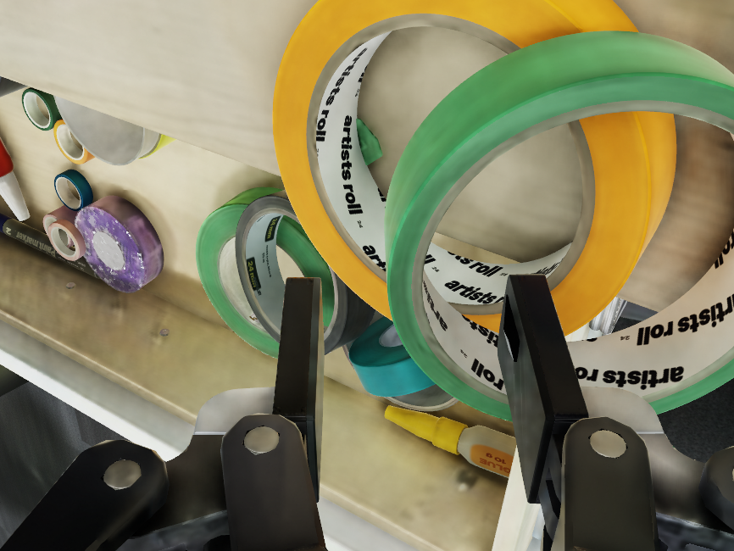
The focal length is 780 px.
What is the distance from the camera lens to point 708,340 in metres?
0.184

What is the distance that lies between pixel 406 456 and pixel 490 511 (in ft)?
0.207

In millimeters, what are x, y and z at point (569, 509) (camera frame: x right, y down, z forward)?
(27, 31, 104)

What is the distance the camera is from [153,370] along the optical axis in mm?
553

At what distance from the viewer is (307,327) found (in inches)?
5.37

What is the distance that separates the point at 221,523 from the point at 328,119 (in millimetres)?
134

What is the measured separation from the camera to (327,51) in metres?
0.199

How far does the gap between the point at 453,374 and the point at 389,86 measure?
0.090 meters

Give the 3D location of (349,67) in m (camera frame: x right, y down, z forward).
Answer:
(-0.005, -0.056, 0.210)

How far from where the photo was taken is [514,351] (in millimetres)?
142

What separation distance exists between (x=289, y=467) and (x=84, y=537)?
28 millimetres

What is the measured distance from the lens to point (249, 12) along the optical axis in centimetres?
23.7

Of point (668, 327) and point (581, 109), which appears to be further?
point (668, 327)

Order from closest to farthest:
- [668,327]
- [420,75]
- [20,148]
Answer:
1. [668,327]
2. [420,75]
3. [20,148]

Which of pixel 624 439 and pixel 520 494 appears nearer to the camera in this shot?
pixel 624 439

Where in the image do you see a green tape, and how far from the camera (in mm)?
(606, 76), 140 mm

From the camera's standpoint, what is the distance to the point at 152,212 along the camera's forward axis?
0.568 m

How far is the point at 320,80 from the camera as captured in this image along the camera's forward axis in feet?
0.672

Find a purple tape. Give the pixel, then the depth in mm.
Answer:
(125, 247), 570 mm
